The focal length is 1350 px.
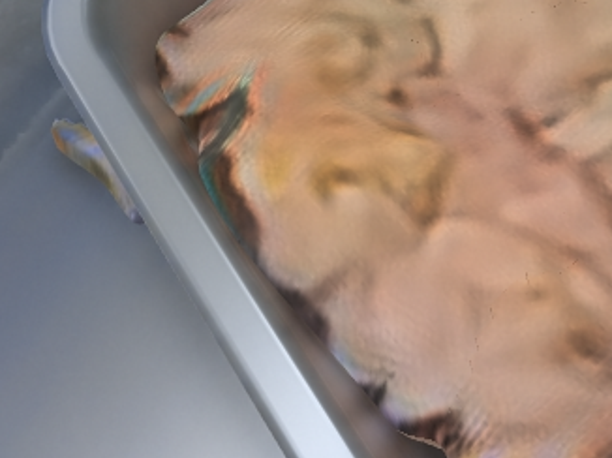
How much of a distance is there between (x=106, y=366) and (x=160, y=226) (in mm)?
55

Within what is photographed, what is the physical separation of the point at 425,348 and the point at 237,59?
0.282 ft

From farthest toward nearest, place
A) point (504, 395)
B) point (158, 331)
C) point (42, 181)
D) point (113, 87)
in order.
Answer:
point (42, 181), point (158, 331), point (113, 87), point (504, 395)

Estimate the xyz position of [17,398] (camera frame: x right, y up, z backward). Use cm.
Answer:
(-6.6, -3.9, -30.8)

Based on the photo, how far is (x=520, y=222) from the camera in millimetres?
267

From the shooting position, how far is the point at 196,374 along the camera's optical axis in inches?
11.79

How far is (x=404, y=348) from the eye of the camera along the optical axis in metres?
0.261

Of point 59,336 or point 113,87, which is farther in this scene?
point 59,336

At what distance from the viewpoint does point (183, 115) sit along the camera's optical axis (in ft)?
1.019

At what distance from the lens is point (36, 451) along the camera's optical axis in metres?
0.299

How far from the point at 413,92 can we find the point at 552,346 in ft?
0.230

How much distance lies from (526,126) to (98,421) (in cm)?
11.4

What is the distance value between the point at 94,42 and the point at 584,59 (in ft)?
0.350

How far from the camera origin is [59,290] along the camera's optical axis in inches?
12.64

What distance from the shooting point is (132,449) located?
29.4cm

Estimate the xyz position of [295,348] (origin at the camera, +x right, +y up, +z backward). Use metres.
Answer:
(-0.002, -0.022, -0.244)

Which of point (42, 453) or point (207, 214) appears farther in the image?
point (42, 453)

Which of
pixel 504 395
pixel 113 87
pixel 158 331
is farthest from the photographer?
pixel 158 331

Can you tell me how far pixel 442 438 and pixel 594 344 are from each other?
0.034 meters

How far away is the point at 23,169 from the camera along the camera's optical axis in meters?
0.344

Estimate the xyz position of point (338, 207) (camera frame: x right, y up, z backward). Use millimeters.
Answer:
(6, 4, -266)

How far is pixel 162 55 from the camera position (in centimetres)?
31.8
